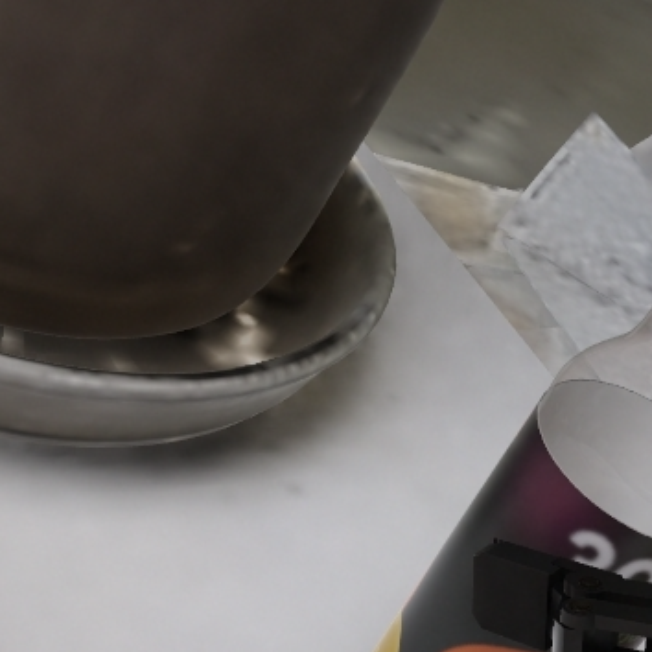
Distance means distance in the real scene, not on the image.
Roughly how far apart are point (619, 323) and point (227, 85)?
2.611 ft

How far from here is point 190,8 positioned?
12.65 inches

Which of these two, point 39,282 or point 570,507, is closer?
point 570,507

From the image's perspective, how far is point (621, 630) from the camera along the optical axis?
0.224 meters

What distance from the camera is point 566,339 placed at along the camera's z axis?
1065 millimetres

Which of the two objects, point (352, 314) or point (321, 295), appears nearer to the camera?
point (352, 314)

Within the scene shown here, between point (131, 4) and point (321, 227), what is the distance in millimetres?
212

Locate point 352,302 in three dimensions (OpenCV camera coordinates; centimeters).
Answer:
(1.0, -0.8, 45.4)

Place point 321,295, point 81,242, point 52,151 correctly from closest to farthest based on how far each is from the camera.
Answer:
point 52,151 → point 81,242 → point 321,295

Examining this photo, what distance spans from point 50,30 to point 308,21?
69 mm

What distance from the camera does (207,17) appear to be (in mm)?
324

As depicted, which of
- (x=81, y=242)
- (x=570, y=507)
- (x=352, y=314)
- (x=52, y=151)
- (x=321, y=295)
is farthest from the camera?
(x=321, y=295)

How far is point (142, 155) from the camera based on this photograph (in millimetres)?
351

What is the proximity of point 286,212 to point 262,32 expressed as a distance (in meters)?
0.083

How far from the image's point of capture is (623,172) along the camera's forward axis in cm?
124.4

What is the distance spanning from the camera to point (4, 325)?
1.311 feet

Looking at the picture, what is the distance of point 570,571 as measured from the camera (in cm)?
24.3

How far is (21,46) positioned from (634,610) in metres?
0.210

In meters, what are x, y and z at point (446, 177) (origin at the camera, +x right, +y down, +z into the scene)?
(0.118, -0.145, 1.211)

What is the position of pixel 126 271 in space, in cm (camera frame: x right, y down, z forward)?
(-6.2, -1.7, 38.3)

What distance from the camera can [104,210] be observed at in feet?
1.191

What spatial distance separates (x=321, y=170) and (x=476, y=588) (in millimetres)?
183
